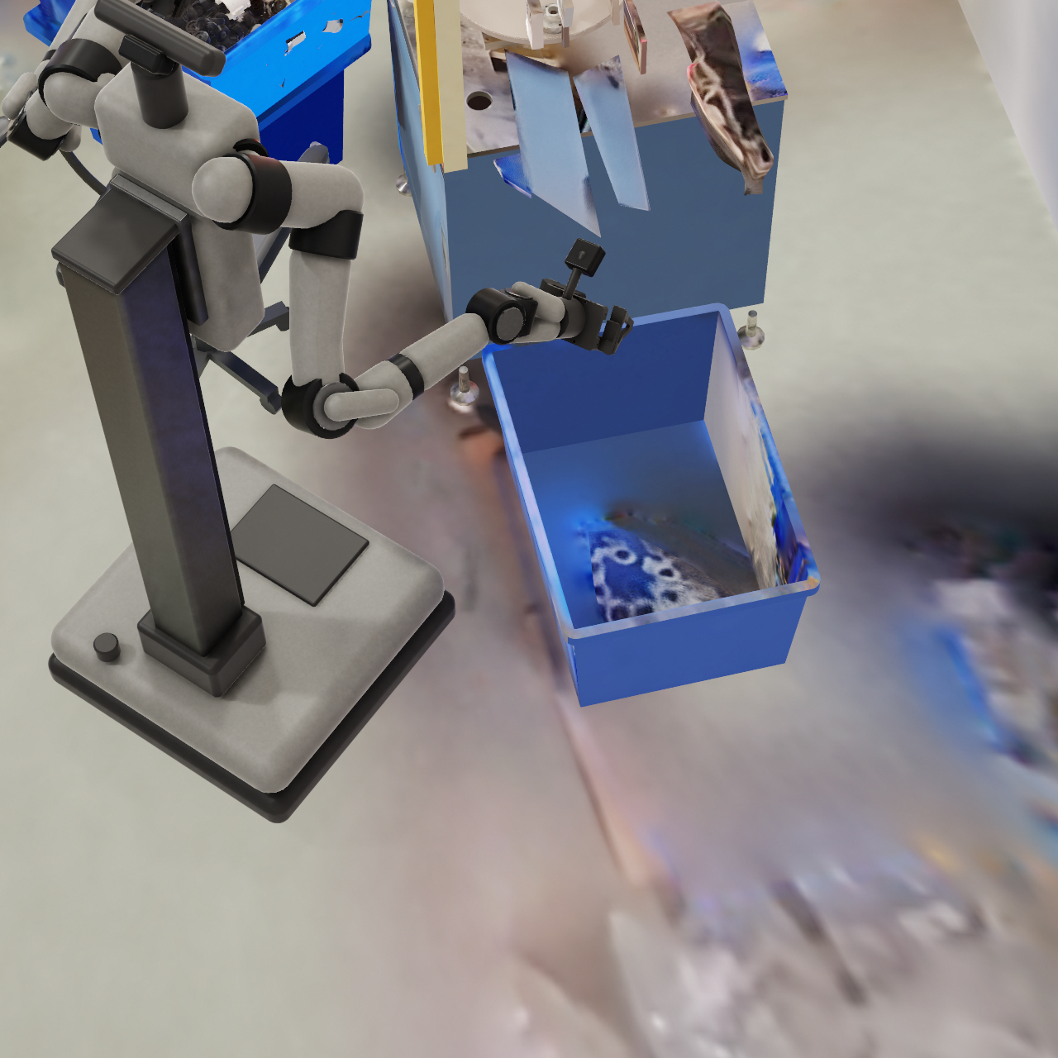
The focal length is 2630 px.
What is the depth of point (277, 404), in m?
4.637
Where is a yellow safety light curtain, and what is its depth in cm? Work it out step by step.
Position in the image: (445, 121)
Endpoints: (420, 86), (463, 84)
Size in pixels = sqrt((463 - 420)^2 + (86 - 84)^2) = 43 px
True size ≈ 6.6 cm
Distance = focal length * true size / size in pixels = 2630 * 6.6 / 43 = 403.7 cm
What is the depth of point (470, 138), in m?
4.178
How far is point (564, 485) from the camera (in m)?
4.566
